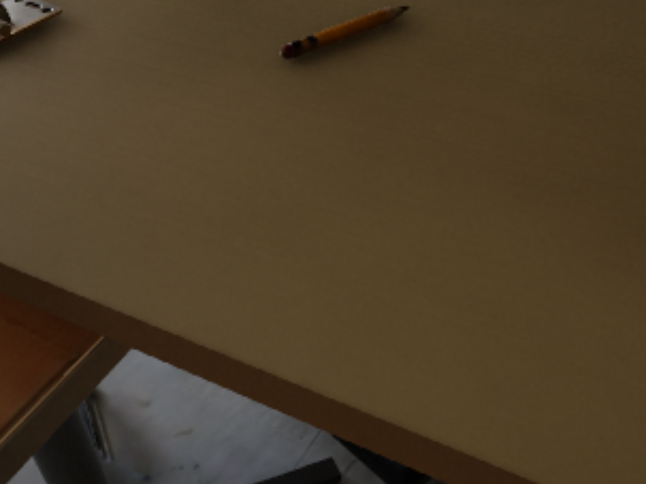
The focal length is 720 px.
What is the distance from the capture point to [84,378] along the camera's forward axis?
0.244 m

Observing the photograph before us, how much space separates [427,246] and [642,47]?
0.185m

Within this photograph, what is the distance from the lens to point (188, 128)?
32.2 centimetres

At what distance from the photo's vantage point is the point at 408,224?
0.270m

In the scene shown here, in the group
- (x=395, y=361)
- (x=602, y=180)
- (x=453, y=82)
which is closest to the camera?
(x=395, y=361)

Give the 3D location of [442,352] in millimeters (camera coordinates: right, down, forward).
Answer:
(37, 35, 223)

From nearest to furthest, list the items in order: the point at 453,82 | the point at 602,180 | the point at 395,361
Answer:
the point at 395,361 < the point at 602,180 < the point at 453,82

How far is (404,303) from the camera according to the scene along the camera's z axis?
9.41 inches

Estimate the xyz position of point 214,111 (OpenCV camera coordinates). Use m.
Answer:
(-0.050, -0.058, 0.332)

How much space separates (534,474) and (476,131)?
0.167 metres

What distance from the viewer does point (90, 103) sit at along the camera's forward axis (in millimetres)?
340

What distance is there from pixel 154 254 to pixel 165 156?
0.206 ft

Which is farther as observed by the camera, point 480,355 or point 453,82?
point 453,82

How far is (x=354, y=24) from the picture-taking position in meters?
0.381

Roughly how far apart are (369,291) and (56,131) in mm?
169

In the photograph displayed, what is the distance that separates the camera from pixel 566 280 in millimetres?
248

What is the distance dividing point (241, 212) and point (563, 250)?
4.60 inches

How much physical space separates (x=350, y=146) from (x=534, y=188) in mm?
76

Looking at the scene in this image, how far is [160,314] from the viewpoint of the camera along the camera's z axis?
0.770ft

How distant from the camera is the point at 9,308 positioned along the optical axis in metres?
0.262

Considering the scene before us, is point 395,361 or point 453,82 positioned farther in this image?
point 453,82

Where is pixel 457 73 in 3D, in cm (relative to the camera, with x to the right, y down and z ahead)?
(6.2, -7.7, 35.6)
